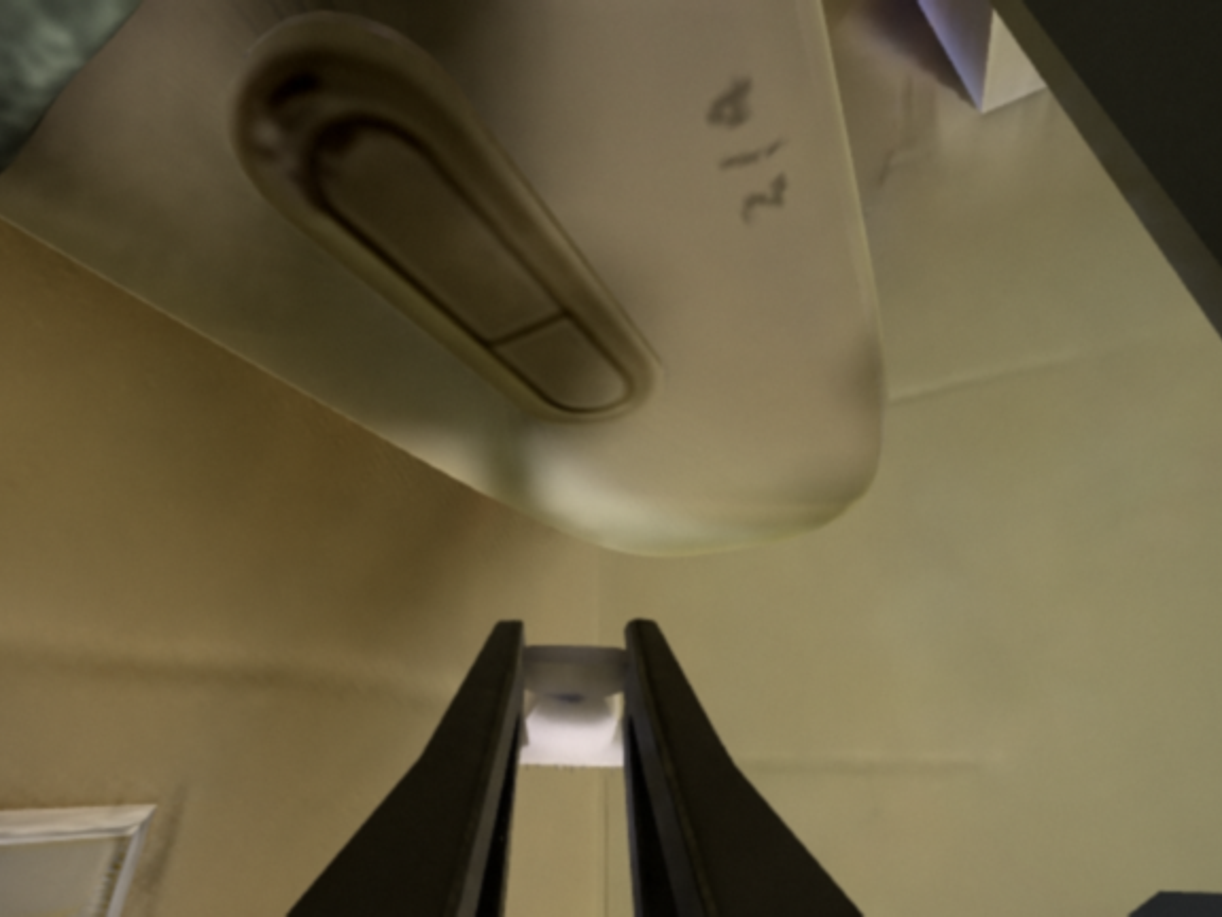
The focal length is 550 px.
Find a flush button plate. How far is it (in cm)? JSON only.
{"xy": [344, 54], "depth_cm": 8.1}
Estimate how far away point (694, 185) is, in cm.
10.2
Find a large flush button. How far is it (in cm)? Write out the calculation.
Pixel: (372, 194)
Edges: (327, 129), (527, 328)
Size in the image = √((527 − 327)² + (328 − 129)²) = 282 px
True size ≈ 5.5 cm
Depth = focal length × true size / size in the image = 550 × 5.5 / 282 = 10.7 cm
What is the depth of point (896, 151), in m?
0.60
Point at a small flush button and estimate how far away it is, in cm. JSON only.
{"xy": [575, 381], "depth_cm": 15.0}
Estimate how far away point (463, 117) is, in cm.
8.9
